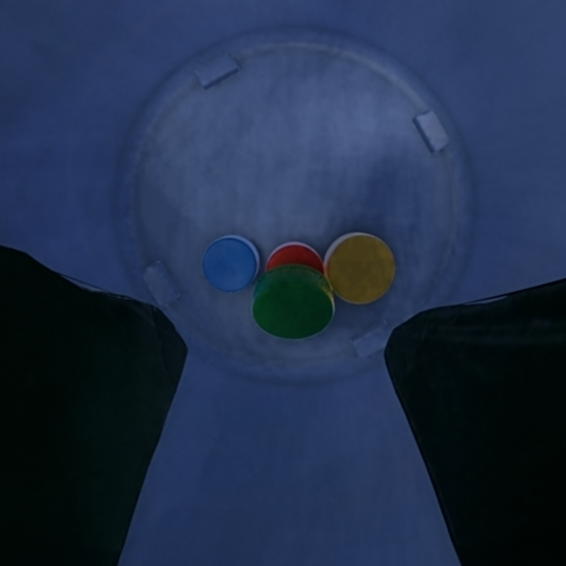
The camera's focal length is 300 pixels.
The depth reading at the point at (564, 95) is 61mm.
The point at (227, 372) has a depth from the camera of 168mm.
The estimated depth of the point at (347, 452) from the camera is 113mm.
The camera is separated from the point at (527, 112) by 84mm.
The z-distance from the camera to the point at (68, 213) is 111mm.
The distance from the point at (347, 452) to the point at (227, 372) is 84mm.
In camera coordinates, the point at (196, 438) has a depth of 111mm.
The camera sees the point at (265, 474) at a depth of 103mm.
